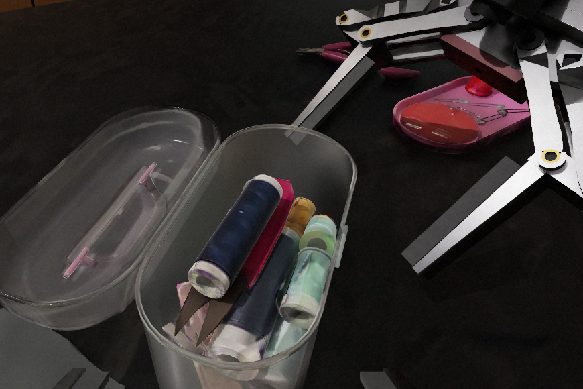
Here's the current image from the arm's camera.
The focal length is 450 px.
Could you tell me the side and height adjustment to line the gripper up with the clear plastic box near <126, 202> (centimetres)? Format: JSON Use signs: + is right and up.
=> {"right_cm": -5.2, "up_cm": 5.7}
What is the depth gap between the gripper fingertips and the navy thread spool near <265, 197>, along the approach direction only (centimetres)? Format: JSON
=> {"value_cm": 4.0}
On which side, left or right, of the fingers is the navy thread spool near <265, 197>? Format: JSON
=> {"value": "right"}
From the jaws, how far left or right is the pink handled cutting pliers near <333, 54> (centimetres)? Format: JSON Count right as positive.
=> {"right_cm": 8.5}
Compute the distance between the fingertips and the point at <343, 49>. In centimetres, please. Format: JSON
=> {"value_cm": 33.6}
